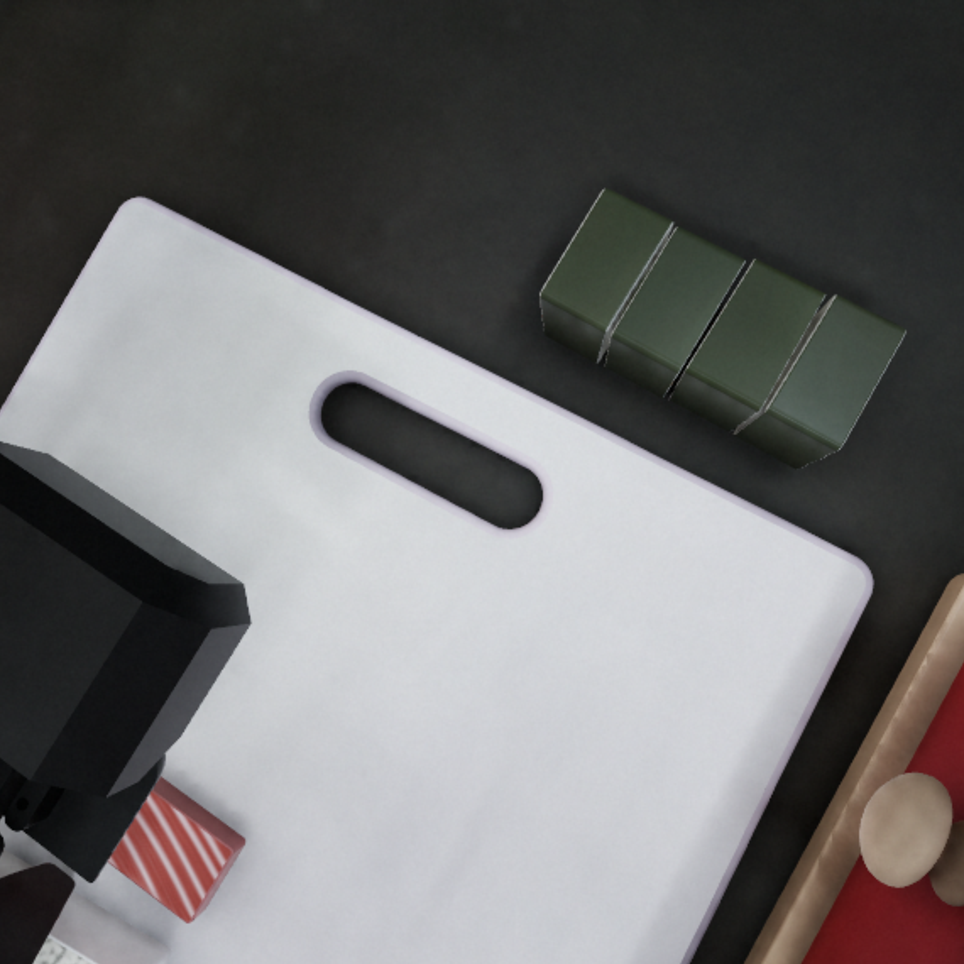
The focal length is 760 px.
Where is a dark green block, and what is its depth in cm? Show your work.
Pixel: (731, 379)
Endpoints: (706, 419), (788, 275)
Apparent size = √((788 − 706)² + (419 − 275)²) = 166 px
Actual size ≈ 4.6 cm
Distance from the camera = focal length × actual size ÷ apparent size = 760 × 4.6 ÷ 166 = 21.1 cm
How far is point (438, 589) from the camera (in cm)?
23.6
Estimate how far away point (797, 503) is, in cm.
23.3
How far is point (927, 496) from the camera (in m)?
0.229
